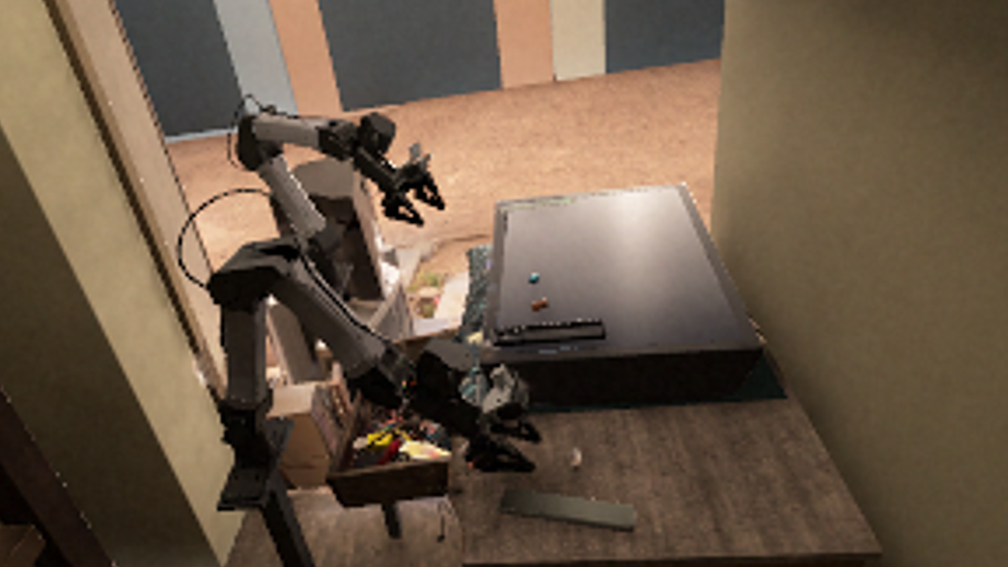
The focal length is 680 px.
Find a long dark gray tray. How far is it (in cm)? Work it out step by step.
Position in the image: (586, 334)
Endpoints: (490, 338), (604, 329)
Size in the image = √((604 - 490)² + (338 - 329)²) = 114 px
Physical size ≈ 20.3 cm
Depth = focal length × physical size / size in the image = 680 × 20.3 / 114 = 121.1 cm
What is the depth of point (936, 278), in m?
0.824
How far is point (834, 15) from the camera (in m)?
1.016
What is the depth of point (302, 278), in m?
0.926
